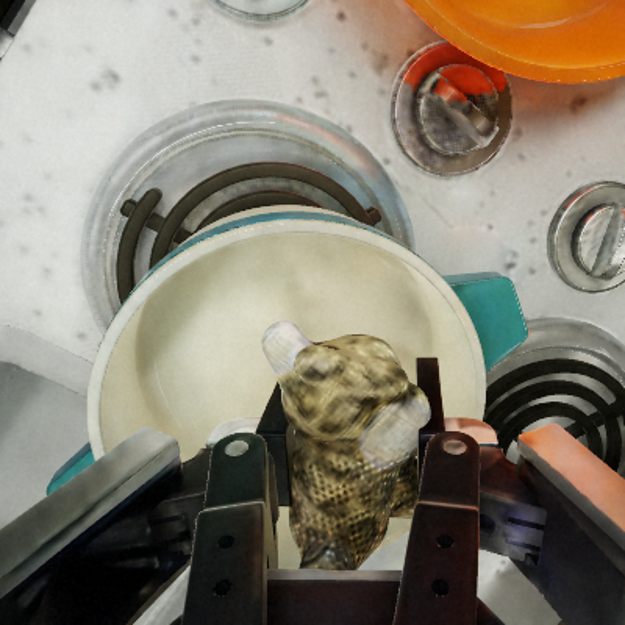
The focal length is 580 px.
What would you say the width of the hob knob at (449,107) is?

Approximately 0.035 m

